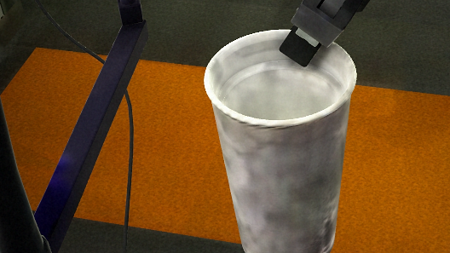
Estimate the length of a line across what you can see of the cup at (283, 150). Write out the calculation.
Real span ≈ 7.7 cm
Edges: (219, 142), (343, 159)
Apparent span = √((343 − 219)² + (159 − 142)²) = 125 px
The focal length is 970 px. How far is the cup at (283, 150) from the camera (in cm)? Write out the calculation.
Distance = focal length × real span ÷ apparent span = 970 × 7.7 ÷ 125 = 59.8 cm
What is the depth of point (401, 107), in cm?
238.2
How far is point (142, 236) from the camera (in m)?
2.115
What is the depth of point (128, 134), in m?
2.367
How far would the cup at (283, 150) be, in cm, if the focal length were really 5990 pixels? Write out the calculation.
Distance = focal length × real span ÷ apparent span = 5990 × 7.7 ÷ 125 = 369.0 cm
